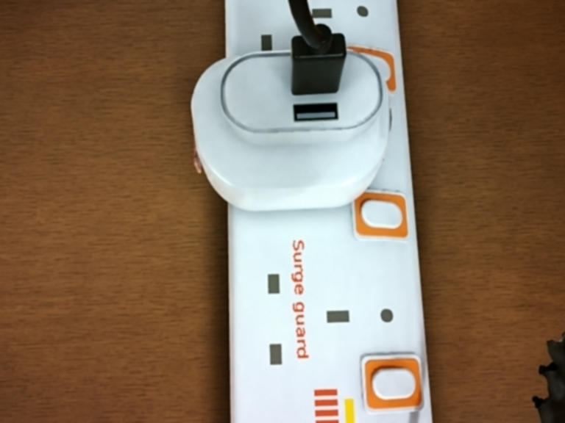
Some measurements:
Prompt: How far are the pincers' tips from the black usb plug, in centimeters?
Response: 9.4

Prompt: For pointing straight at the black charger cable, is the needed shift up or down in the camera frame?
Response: up

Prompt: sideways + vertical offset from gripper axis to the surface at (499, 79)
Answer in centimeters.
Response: right by 9.2 / up by 2.8

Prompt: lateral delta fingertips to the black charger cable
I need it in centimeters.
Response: right by 1.0

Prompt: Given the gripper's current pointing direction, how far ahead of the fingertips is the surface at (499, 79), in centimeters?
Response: 17.0

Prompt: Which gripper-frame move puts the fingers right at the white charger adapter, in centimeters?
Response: right by 0.1 / up by 1.0 / forward by 9.5

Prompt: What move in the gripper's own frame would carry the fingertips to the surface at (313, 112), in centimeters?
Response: right by 1.5 / up by 2.5 / forward by 9.8

